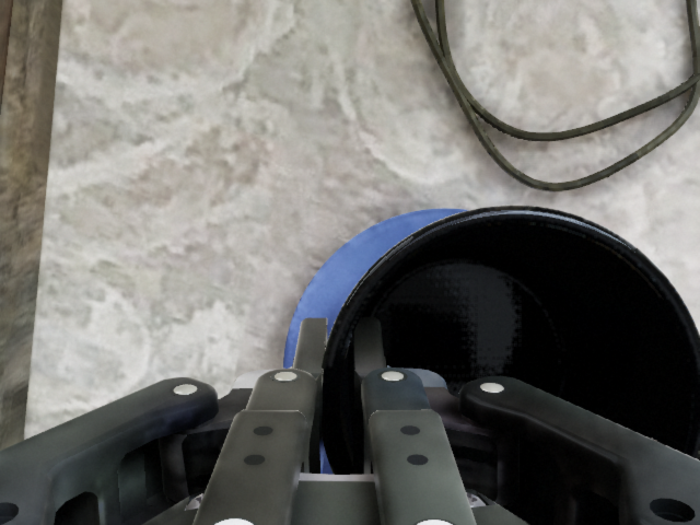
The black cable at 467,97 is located 128 mm from the end effector's fingertips.
